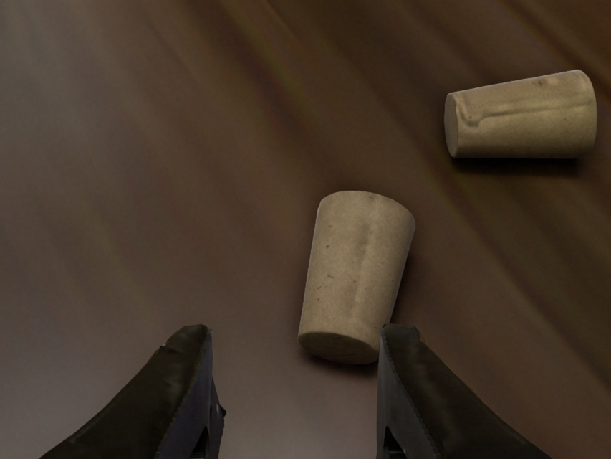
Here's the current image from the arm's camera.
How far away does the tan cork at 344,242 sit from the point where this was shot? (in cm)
15.5

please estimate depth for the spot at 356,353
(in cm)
15.4

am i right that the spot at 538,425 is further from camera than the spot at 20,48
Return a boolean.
false

